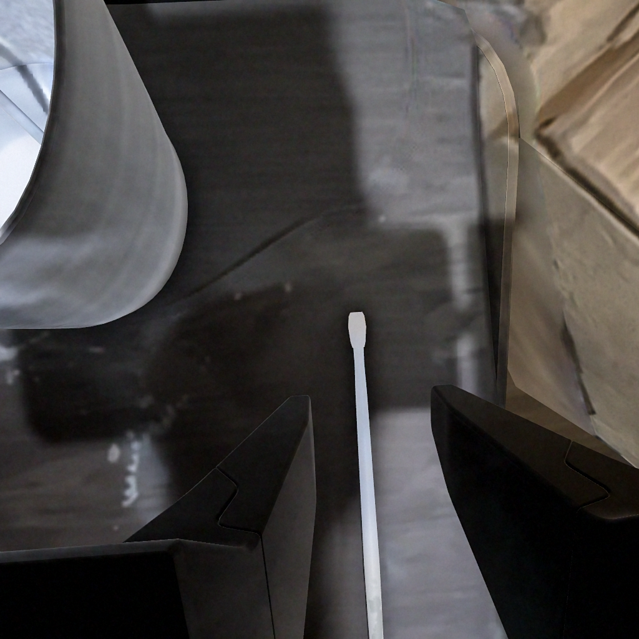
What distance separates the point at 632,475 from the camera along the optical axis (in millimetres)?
64

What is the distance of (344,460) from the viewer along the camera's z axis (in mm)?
192

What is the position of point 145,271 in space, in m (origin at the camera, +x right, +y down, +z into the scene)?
(-0.048, -0.013, 0.147)

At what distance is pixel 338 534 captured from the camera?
194 millimetres

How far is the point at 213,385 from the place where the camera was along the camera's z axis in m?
0.190

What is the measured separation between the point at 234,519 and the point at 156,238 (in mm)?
100

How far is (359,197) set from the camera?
0.186 meters

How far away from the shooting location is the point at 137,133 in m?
0.113

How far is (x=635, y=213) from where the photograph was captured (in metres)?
0.202

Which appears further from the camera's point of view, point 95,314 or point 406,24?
point 406,24

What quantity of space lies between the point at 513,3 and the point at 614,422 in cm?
22.5

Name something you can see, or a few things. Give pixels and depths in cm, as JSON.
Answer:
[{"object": "thin white stick", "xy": [372, 606], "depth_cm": 18.9}]

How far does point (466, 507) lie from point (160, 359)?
13.0 centimetres

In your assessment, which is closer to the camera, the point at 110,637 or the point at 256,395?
the point at 110,637

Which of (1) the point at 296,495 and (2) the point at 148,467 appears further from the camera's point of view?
(2) the point at 148,467

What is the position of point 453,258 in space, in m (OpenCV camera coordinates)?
(0.047, -0.021, 0.187)

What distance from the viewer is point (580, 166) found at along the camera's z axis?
205mm

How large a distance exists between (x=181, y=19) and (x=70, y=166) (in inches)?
4.88
